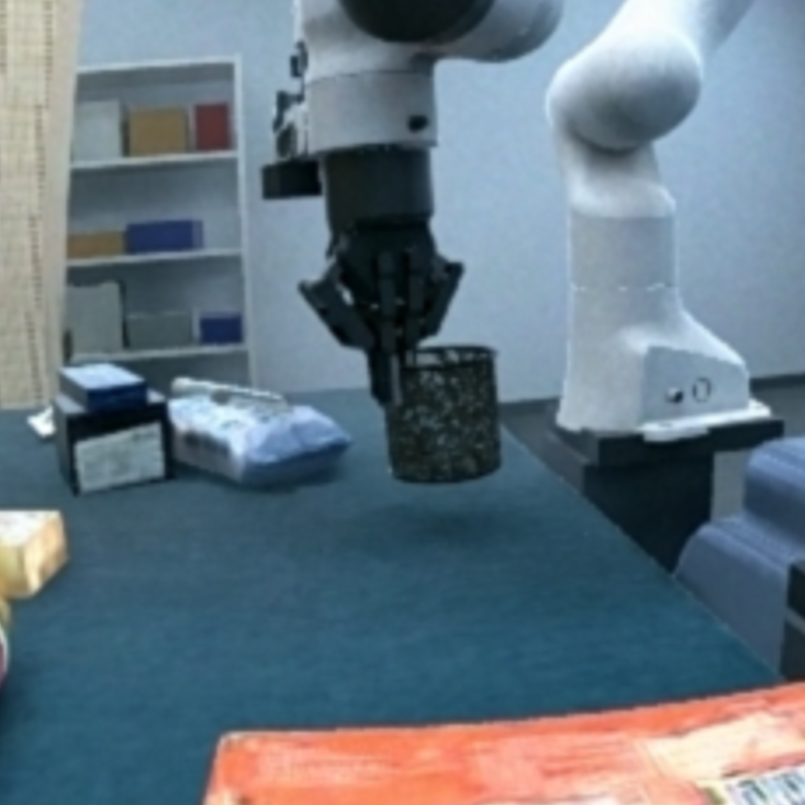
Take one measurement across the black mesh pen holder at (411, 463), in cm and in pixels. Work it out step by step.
Real span ≈ 7.8 cm
Opposite edges: (385, 414), (497, 414)
Span in pixels = 497 - 385 = 112 px
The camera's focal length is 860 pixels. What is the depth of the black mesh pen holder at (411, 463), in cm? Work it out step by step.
Distance from the camera = focal length × real span / span in pixels = 860 × 7.8 / 112 = 59.9 cm
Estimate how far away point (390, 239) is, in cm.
57.2
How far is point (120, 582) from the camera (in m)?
0.542
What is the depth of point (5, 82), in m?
1.181
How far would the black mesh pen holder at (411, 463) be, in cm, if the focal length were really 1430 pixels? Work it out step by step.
Distance from the camera = focal length × real span / span in pixels = 1430 × 7.8 / 112 = 99.6 cm
